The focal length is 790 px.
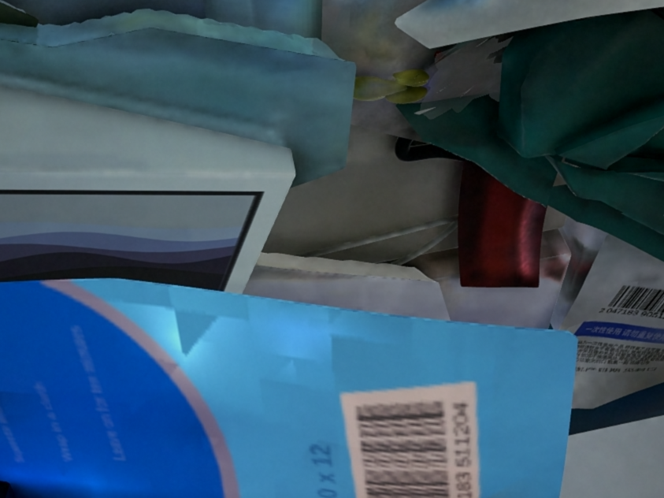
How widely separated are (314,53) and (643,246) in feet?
0.590

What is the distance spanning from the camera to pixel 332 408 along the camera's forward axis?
89mm

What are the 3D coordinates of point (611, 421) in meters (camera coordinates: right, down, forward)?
(0.167, 0.103, 0.479)

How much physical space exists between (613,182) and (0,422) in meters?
0.231

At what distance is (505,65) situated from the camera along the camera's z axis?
0.257m

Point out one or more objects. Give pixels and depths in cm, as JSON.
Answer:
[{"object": "packet", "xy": [479, 13], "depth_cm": 21.4}]

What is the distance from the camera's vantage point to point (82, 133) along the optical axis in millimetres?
206

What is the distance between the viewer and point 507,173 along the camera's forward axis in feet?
0.945

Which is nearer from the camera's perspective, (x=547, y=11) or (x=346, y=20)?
(x=547, y=11)

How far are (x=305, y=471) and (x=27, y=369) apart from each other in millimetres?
36

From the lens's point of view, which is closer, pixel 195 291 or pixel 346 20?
pixel 195 291

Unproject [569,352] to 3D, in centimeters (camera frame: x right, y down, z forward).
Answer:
(2.4, 1.0, 8.0)

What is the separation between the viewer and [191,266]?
0.256 meters

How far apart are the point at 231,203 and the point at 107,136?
4.0 centimetres

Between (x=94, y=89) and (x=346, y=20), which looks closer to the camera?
(x=94, y=89)

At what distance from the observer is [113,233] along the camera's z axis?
230 millimetres

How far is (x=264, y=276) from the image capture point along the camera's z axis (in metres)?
0.314

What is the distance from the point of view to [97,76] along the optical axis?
20.6cm
